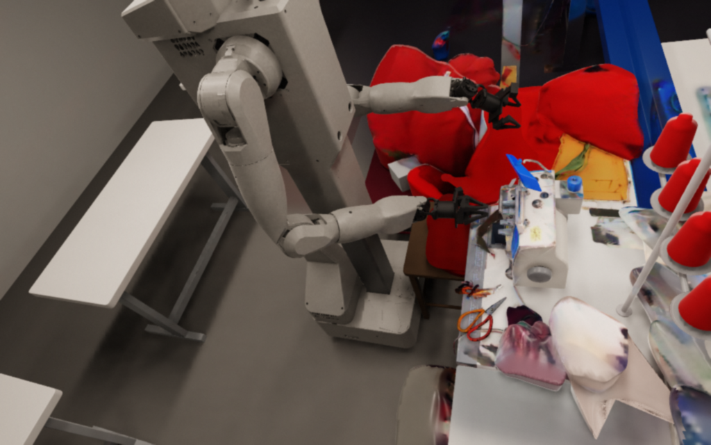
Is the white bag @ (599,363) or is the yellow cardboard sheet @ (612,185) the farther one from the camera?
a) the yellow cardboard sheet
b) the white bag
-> a)
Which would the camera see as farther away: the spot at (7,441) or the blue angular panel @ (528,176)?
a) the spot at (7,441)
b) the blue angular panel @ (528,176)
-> a)
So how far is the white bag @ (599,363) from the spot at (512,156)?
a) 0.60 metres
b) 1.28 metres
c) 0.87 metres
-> a)
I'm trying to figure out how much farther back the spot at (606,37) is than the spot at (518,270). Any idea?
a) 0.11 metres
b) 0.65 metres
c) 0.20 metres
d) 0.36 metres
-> b)
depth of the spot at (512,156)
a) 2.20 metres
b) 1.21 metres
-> b)
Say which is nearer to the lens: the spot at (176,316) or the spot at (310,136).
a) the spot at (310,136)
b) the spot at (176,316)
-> a)
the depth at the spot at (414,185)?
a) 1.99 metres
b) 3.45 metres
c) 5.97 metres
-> a)
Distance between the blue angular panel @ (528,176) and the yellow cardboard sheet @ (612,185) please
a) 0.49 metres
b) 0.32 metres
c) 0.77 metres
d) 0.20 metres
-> a)
